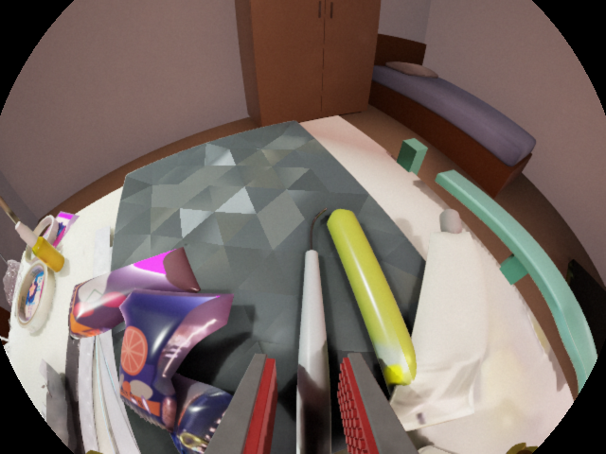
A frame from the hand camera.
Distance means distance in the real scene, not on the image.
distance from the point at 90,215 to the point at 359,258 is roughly 324 millimeters
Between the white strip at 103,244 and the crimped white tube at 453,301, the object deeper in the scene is the white strip.
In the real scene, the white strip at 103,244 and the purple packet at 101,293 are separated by 118 millimeters, point to point.
